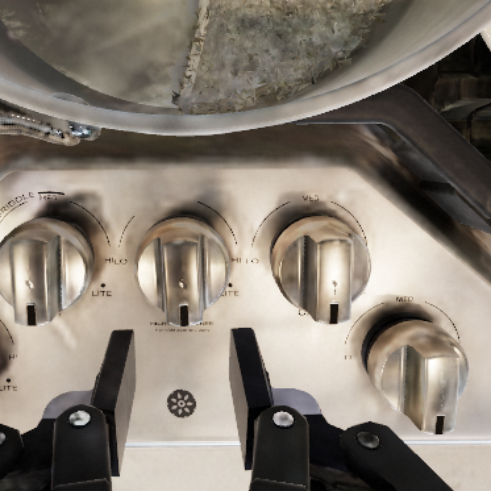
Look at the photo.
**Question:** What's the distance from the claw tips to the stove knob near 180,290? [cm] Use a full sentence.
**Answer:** The stove knob near 180,290 sits 4.7 cm from the gripper's fingertips.

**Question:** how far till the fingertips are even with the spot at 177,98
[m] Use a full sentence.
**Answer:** For the fingertips to be even with the spot at 177,98, the arm must advance 0.059 m.

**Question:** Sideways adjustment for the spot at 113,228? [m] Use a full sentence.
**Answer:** Lining my fingers up with the spot at 113,228 takes a sideways move of 0.033 m to the left.

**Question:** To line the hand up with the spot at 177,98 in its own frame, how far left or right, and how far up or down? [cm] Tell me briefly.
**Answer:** Move 0.2 cm to the left and 7.3 cm up.

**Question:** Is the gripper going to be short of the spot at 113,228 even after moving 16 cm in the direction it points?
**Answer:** No.

